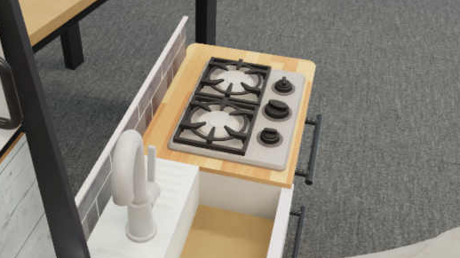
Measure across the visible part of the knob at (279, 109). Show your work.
True span ≈ 4.7 cm
Edges: (264, 109), (289, 109)
Apparent span = 289 − 264 = 25 px
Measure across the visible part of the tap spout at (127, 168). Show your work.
True span ≈ 9.1 cm
Edges: (124, 131), (130, 203)
Apparent span = √((130 − 124)² + (203 − 131)²) = 72 px
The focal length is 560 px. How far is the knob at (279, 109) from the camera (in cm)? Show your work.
Distance = focal length × true span / apparent span = 560 × 4.7 / 25 = 105.3 cm
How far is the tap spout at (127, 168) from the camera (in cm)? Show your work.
Distance = focal length × true span / apparent span = 560 × 9.1 / 72 = 70.8 cm
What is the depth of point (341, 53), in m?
2.208
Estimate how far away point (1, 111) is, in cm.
48.5
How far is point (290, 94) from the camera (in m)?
1.117
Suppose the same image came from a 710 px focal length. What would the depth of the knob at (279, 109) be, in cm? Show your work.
Distance = focal length × true span / apparent span = 710 × 4.7 / 25 = 133.5 cm
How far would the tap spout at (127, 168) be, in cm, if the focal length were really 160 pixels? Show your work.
Distance = focal length × true span / apparent span = 160 × 9.1 / 72 = 20.2 cm
